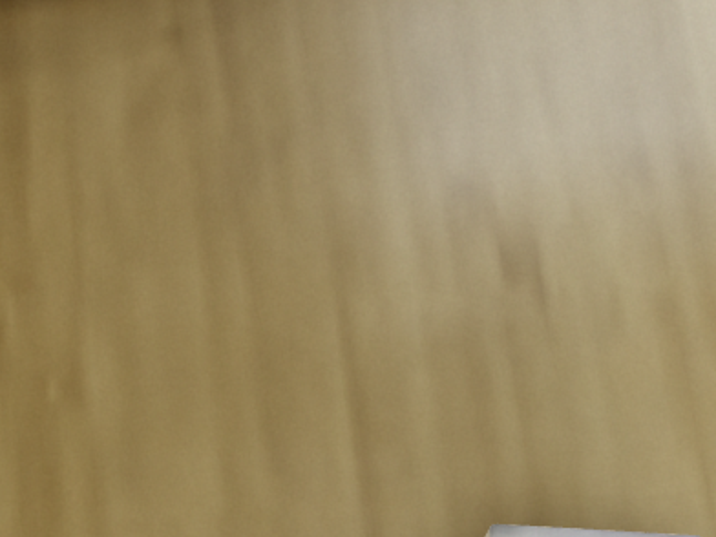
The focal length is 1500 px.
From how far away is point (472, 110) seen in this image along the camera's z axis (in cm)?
29.3

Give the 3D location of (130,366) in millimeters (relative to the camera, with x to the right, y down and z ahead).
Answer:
(-41, 18, 275)

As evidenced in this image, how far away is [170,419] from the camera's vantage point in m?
0.272

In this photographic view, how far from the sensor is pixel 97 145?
29.0 cm

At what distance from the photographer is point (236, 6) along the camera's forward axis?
30.0 centimetres

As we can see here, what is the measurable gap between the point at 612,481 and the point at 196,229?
0.090 metres

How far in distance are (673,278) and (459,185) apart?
4.4 cm

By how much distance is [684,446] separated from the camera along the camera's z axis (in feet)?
0.885

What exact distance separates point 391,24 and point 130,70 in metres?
0.052

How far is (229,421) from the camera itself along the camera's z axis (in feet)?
0.891

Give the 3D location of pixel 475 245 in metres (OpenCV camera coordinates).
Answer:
(0.022, -0.004, 0.283)

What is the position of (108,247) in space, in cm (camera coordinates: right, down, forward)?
(-4.6, -0.4, 28.3)

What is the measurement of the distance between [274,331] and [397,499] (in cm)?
3.9

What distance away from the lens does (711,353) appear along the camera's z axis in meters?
0.276

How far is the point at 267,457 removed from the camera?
26.9 cm

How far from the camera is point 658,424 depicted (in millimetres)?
271

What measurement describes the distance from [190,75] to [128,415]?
0.224 feet
